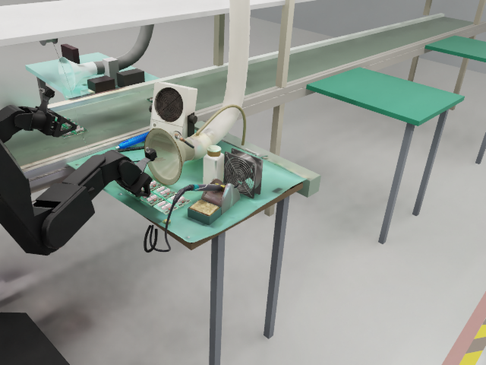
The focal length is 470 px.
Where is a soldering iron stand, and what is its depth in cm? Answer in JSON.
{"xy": [230, 195], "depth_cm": 139.8}
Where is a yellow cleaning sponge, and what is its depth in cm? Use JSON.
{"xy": [200, 208], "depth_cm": 136.6}
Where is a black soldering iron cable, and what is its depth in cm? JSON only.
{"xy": [175, 200], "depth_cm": 122.4}
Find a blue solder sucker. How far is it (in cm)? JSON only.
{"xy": [134, 142], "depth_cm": 175.0}
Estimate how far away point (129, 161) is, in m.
1.314
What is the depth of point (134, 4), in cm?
189.4
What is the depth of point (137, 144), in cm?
177.2
